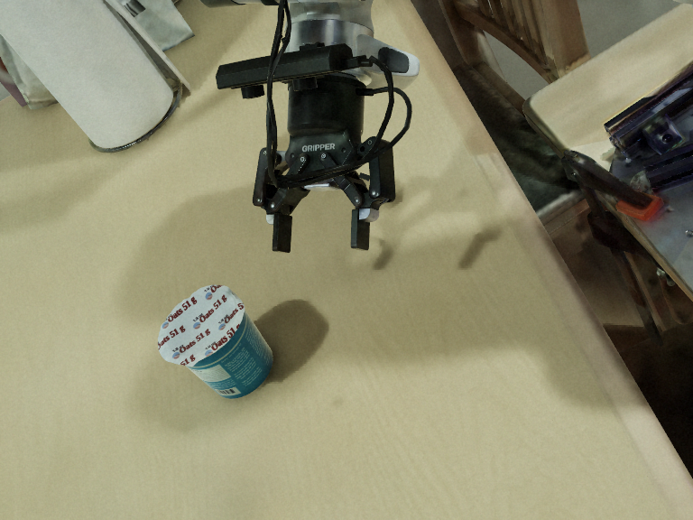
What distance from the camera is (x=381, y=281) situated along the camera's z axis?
114.9 centimetres

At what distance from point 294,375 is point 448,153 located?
0.31 metres

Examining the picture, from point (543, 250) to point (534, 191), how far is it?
0.56 meters

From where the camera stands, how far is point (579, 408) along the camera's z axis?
3.097 feet

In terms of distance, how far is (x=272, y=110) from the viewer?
0.90m

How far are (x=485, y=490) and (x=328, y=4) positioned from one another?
46.7cm

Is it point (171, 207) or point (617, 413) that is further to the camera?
point (171, 207)

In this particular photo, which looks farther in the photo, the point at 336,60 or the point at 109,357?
the point at 109,357

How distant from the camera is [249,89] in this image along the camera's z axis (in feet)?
3.38

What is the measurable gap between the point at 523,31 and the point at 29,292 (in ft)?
2.57

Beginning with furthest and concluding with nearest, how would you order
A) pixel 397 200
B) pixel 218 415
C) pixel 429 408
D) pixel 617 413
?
1. pixel 397 200
2. pixel 218 415
3. pixel 429 408
4. pixel 617 413

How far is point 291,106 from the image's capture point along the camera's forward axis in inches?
41.98

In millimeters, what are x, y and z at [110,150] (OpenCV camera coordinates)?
(-327, -152, 1543)

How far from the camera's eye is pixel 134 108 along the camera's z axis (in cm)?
149.9

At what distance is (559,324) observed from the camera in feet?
3.31

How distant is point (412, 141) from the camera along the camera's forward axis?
4.170 feet

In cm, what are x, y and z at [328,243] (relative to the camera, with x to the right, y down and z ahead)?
(-2.0, -1.8, 122.4)
